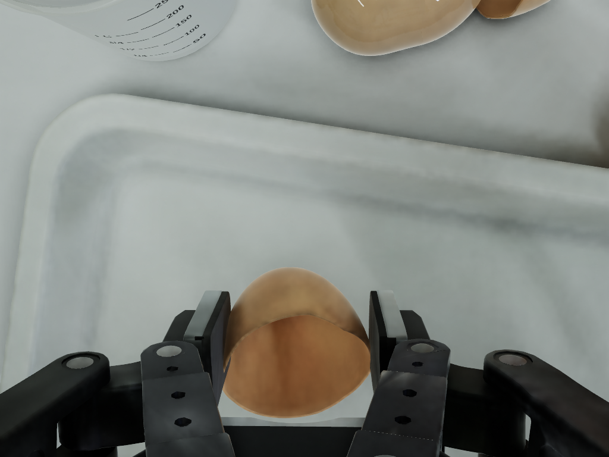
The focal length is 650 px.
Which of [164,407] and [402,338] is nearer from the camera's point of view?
[164,407]

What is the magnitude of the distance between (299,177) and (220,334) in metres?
0.09

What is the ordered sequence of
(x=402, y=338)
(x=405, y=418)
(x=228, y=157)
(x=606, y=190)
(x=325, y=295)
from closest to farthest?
(x=405, y=418), (x=402, y=338), (x=325, y=295), (x=606, y=190), (x=228, y=157)

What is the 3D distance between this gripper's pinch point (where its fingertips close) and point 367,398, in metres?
0.08

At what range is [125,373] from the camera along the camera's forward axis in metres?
0.14

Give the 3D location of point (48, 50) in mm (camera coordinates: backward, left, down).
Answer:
(-273, 107, -75)

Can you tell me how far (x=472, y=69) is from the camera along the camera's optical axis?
0.834 ft

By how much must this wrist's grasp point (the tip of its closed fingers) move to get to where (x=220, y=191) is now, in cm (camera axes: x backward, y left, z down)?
(-6.9, 3.2, -4.1)

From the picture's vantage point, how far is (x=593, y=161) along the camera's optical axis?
0.817 ft

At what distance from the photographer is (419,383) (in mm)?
118

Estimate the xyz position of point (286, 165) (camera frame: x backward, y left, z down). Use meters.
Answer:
(-0.240, 0.006, -0.023)

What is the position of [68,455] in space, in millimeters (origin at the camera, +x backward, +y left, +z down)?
(-138, 50, 48)

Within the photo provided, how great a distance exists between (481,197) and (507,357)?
10.5cm

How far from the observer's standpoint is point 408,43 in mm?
233

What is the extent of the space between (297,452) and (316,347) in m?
0.10

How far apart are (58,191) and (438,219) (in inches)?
5.63

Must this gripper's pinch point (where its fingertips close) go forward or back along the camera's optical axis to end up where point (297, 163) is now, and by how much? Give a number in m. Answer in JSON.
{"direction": "forward", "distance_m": 0.045}

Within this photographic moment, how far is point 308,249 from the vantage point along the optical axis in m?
0.26

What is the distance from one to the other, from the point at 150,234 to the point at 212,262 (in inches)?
1.09

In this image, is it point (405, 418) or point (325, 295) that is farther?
point (325, 295)

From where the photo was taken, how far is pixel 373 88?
0.847 ft

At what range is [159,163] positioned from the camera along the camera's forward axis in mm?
260

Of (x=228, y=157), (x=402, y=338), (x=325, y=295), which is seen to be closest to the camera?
(x=402, y=338)

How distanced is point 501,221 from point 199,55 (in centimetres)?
13.7

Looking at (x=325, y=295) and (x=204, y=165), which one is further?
(x=204, y=165)

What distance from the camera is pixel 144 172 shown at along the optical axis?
0.26m

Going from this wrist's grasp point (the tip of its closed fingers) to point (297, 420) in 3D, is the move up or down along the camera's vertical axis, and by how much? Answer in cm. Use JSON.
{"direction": "down", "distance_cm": 4.9}
